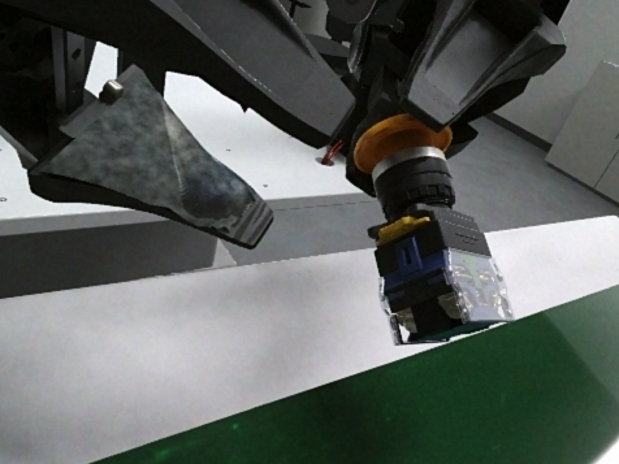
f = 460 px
Input: Depth of the yellow button at (414, 254) from the viewer?
Output: 5.6 inches
Input: Checking: how far is the yellow button at (414, 254) from pixel (121, 351)?
Output: 7.6 inches
Input: How far is pixel (393, 463) from me, looking through this camera?
Output: 6.6 inches
